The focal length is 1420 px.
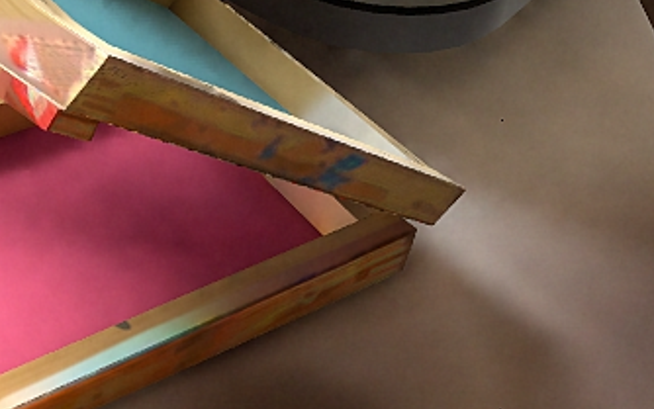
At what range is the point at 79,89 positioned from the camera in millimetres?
716

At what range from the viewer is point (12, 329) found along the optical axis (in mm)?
986

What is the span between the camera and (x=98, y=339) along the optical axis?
94.9 centimetres

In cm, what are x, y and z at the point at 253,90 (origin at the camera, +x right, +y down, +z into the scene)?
(-5.7, -8.8, 110.2)

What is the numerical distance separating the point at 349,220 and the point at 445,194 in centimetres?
8.5

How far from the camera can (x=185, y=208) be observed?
3.646ft

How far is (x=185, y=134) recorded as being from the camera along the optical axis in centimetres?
79.7

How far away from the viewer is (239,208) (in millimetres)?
1122

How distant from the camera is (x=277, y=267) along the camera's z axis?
103.2 centimetres

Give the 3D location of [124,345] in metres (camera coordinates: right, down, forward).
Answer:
(-0.136, 0.094, 0.947)

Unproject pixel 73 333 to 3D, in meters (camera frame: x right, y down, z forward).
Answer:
(-0.178, 0.091, 0.994)

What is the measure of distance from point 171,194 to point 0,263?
155mm

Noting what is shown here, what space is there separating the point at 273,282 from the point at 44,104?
13.28 inches

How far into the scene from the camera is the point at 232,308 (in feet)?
3.247

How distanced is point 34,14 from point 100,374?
28.2 cm

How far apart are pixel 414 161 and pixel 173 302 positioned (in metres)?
0.212

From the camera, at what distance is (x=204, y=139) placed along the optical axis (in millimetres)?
813
